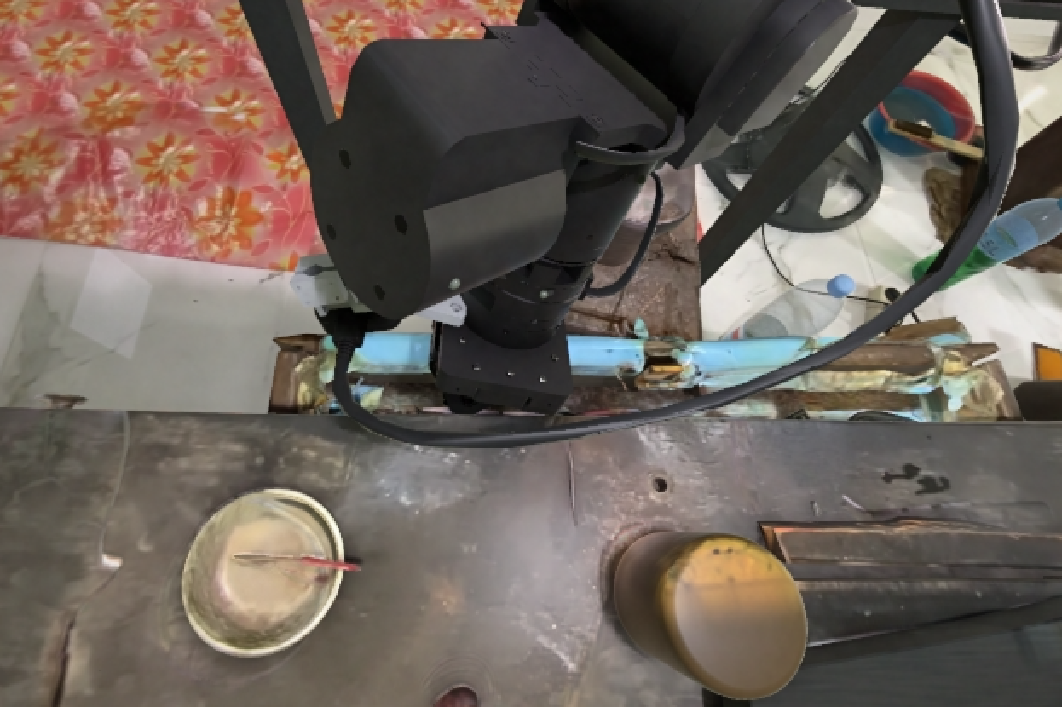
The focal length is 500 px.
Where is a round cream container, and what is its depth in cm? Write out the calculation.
Position in the image: (275, 598)
Opposite edges: (209, 519), (315, 624)
Size in pixels = √((315 - 209)² + (624 - 519)²) = 149 px
True size ≈ 6.8 cm
Depth = focal length × true size / size in pixels = 500 × 6.8 / 149 = 22.8 cm
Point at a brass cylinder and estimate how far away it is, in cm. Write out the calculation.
Position in the image: (747, 615)
Opposite edges: (676, 669), (753, 541)
Size in pixels = √((753 - 676)² + (669 - 541)²) = 149 px
True size ≈ 5.6 cm
Depth = focal length × true size / size in pixels = 500 × 5.6 / 149 = 18.8 cm
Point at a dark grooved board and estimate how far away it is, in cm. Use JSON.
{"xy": [899, 597], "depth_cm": 24.3}
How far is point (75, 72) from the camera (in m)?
1.19
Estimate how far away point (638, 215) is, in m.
0.31
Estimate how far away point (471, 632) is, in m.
0.24
